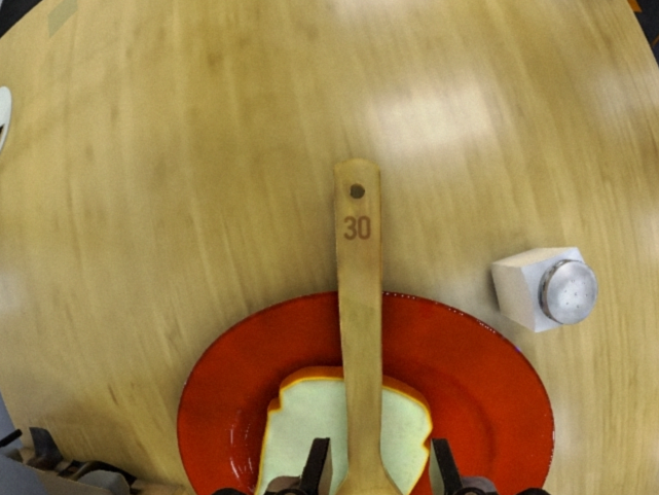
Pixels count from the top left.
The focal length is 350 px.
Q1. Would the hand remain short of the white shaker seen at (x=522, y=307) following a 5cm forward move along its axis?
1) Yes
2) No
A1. 2

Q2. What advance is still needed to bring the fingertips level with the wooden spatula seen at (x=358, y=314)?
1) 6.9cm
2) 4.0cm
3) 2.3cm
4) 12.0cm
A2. 2

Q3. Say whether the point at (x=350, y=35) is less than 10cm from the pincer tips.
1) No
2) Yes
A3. 1

